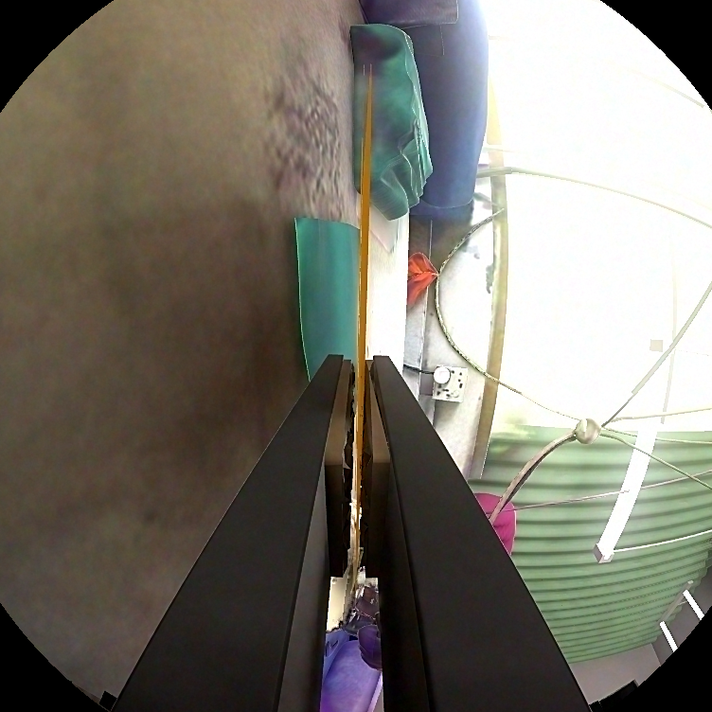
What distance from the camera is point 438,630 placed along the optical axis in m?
0.012

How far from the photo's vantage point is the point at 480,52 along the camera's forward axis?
1.046 feet

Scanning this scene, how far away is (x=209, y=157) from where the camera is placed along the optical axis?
9.7 cm

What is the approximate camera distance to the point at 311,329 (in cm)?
20.4

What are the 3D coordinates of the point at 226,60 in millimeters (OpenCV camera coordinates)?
(-62, -141, 82)

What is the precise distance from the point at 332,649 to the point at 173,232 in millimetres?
749

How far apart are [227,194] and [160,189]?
39mm

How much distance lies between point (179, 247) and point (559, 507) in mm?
1190

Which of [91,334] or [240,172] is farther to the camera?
[240,172]

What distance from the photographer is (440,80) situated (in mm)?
374

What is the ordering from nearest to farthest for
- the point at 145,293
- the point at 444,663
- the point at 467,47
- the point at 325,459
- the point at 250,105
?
the point at 444,663 → the point at 325,459 → the point at 145,293 → the point at 250,105 → the point at 467,47

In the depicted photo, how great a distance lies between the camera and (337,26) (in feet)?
0.547

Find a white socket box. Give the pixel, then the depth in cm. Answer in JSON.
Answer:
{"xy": [446, 390], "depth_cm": 74.4}

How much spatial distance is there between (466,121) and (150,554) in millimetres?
763

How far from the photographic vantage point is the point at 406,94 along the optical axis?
22.7 cm

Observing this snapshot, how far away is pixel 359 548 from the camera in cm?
26.8

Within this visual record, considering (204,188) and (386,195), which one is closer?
(204,188)

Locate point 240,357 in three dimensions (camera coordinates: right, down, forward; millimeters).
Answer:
(-57, 1, 141)
